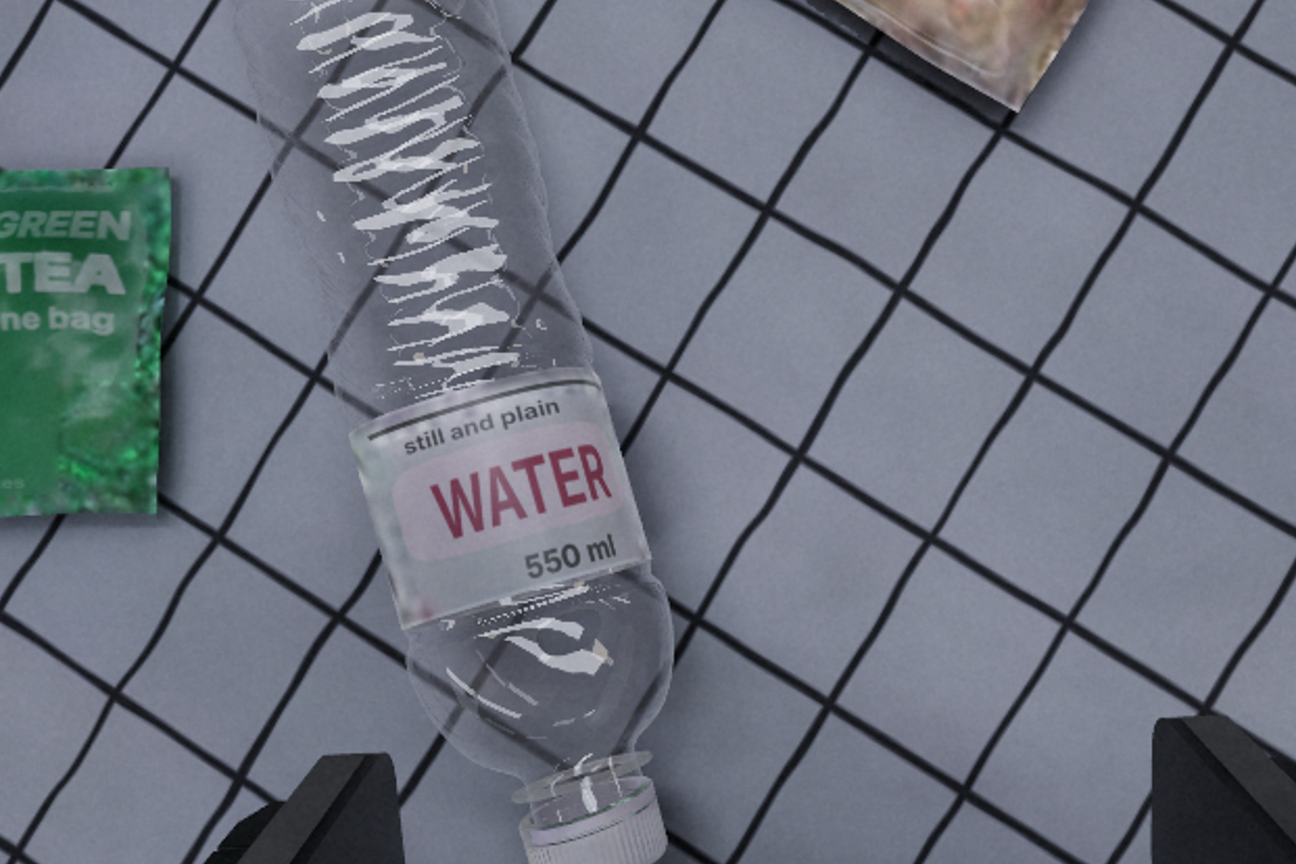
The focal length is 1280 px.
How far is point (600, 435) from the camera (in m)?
0.278
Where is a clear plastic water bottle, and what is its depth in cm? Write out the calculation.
Position in the image: (366, 1)
Endpoints: (334, 389), (582, 317)
Size in the image = sqrt((582 - 334)^2 + (389 - 317)^2) = 258 px
Real size ≈ 5.6 cm
Distance from the camera = focal length * real size / size in the image = 1280 * 5.6 / 258 = 27.8 cm
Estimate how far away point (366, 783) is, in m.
0.134
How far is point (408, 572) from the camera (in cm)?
26.8
